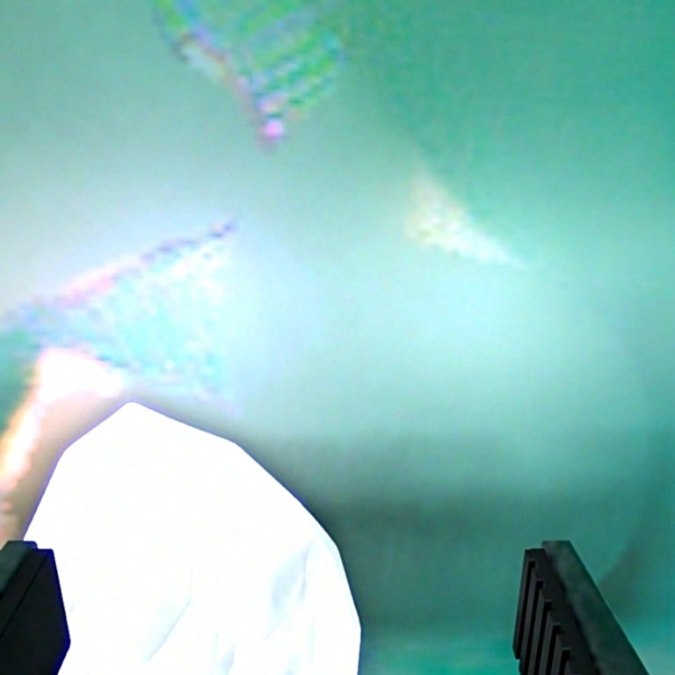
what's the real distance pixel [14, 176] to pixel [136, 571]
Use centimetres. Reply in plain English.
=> Roughly 9 cm in a straight line.
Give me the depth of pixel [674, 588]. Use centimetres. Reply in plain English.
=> The depth is 18 cm.
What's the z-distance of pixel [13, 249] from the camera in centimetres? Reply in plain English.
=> 16 cm or so.
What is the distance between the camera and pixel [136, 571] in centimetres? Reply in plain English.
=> It's roughly 15 cm from the lens.
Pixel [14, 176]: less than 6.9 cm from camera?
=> No.
